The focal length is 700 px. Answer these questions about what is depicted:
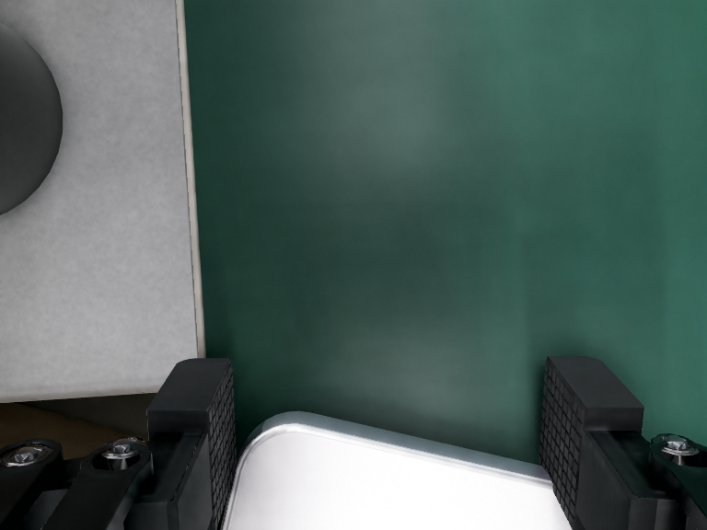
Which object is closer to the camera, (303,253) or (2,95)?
(303,253)

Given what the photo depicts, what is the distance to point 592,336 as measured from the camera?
0.359ft

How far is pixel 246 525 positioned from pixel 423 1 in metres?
0.082

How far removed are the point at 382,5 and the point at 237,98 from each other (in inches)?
1.03

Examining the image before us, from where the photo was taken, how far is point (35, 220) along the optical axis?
1.899 feet

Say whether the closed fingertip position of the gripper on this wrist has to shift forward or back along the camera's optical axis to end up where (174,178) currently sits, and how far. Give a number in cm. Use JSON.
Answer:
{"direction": "forward", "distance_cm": 47.6}

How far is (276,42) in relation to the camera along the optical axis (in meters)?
0.107

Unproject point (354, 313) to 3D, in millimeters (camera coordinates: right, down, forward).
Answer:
(0, 7, 109)

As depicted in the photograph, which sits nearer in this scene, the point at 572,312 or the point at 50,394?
the point at 572,312

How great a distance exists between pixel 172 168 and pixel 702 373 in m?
0.520

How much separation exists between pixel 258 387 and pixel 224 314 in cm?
1.3

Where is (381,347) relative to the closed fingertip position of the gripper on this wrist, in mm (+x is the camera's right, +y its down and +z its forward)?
(-1, -10, 6)

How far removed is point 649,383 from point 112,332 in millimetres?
535

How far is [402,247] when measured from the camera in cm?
10.8

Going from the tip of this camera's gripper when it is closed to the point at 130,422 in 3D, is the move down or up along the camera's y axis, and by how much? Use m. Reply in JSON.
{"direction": "down", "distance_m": 0.169}

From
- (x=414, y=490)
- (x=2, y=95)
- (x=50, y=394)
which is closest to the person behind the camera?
(x=414, y=490)

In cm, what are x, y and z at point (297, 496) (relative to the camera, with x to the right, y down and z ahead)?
(-0.8, 3.3, 10.1)

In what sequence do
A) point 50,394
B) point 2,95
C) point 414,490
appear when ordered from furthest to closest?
point 50,394 → point 2,95 → point 414,490

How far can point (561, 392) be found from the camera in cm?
9.8

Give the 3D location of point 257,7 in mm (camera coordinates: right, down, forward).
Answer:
(-15, -39, 107)

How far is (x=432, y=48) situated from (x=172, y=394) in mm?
63

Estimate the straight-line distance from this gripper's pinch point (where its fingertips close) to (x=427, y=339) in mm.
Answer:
15

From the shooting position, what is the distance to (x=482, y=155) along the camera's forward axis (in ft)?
0.354

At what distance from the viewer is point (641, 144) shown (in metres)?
0.108

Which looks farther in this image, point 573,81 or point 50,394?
point 50,394

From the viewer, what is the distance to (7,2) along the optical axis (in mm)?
572

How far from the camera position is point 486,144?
108 mm
